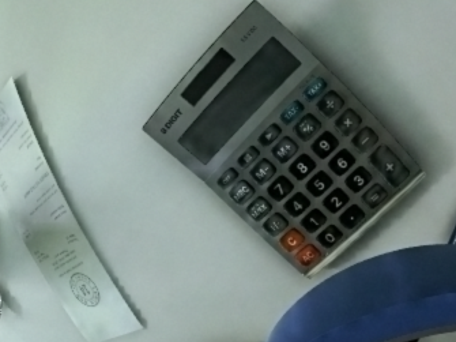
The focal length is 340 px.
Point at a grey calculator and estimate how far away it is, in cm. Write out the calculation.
Position in the image: (240, 100)
Opposite edges: (196, 61), (372, 226)
Size in pixels = √((372 − 196)² + (226 − 61)²) = 241 px
Real size ≈ 13.9 cm
Depth = focal length × real size ÷ size in pixels = 340 × 13.9 ÷ 241 = 19.6 cm
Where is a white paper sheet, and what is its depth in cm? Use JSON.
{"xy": [2, 121], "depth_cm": 24.5}
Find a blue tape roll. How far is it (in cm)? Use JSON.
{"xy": [432, 305], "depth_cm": 5.4}
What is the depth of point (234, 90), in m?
0.18
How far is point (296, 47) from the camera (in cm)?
17.7
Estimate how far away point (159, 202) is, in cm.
23.0
